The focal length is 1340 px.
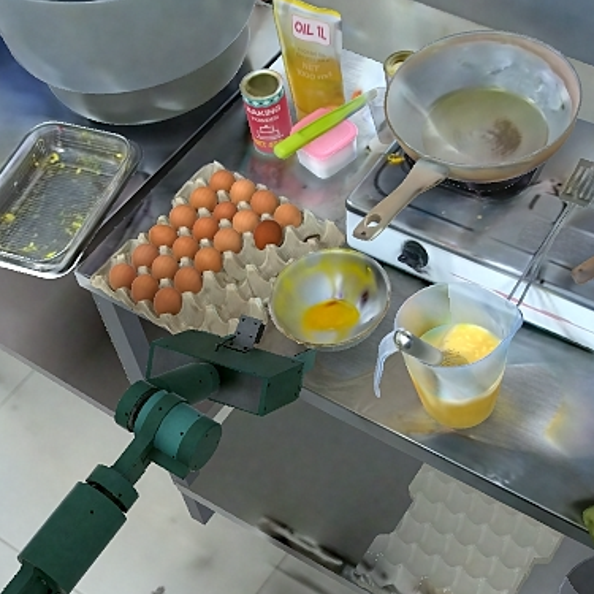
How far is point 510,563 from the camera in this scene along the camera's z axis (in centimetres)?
252.6

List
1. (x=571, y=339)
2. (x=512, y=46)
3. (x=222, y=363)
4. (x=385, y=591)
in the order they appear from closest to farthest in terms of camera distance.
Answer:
(x=222, y=363)
(x=571, y=339)
(x=512, y=46)
(x=385, y=591)

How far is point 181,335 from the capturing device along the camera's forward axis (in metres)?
1.546

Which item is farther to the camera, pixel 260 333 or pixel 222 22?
pixel 222 22

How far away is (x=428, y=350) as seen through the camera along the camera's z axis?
179.9 cm

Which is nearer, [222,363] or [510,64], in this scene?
[222,363]

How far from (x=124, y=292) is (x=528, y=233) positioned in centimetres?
64.0

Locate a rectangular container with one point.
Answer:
[51,165]

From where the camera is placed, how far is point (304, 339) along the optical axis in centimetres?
206.2

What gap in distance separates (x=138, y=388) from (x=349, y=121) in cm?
103.6

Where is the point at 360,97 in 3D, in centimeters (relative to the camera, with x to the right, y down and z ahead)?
(10.8, -34.3, 229.1)

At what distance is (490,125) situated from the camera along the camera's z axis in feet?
6.934

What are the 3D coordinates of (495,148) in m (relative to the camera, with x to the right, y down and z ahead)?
(0.310, -0.233, 2.083)

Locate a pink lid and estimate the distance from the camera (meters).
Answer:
[330,143], 2.247 meters

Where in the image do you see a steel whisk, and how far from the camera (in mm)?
[431,355], 1814 mm

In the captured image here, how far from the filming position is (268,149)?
7.631ft

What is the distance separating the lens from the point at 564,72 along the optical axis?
2.078 meters

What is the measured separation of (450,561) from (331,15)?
3.451ft

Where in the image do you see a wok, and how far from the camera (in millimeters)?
[445,119], 2136 millimeters

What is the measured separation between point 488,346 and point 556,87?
46.3cm

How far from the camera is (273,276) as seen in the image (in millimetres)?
2167
